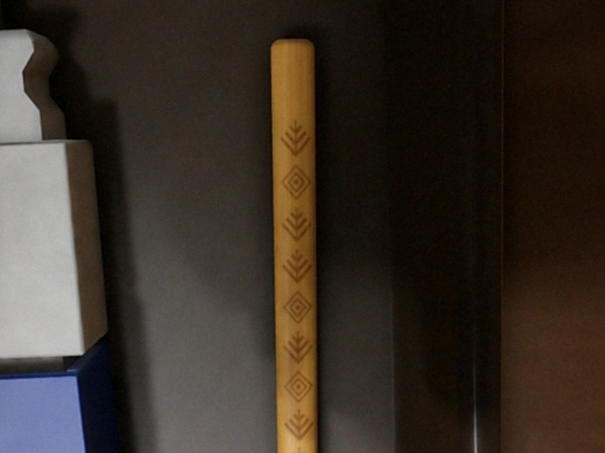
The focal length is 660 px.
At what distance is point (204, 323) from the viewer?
0.116 m

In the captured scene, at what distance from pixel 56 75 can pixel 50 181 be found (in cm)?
2.1

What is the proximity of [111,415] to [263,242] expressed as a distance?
0.041 m

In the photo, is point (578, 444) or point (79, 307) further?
point (578, 444)

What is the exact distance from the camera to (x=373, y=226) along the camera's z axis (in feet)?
0.371

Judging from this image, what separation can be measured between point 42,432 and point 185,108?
0.187ft

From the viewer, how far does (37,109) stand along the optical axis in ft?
0.329

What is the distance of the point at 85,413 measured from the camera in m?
0.104

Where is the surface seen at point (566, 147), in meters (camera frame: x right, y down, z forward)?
(0.046, -0.014, 0.114)

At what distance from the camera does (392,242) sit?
0.371 feet

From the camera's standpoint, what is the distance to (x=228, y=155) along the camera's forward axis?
111 mm

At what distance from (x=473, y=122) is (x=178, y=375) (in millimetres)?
67

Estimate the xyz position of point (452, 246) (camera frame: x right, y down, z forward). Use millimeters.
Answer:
(23, 3, 101)

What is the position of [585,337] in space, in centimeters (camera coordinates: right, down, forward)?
(5.2, 2.0, 12.0)

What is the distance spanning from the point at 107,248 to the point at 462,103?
0.064 meters

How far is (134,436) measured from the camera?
120 mm

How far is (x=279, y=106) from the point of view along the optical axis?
104 mm

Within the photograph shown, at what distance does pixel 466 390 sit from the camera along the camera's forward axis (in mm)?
103

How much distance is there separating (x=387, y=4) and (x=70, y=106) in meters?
0.055
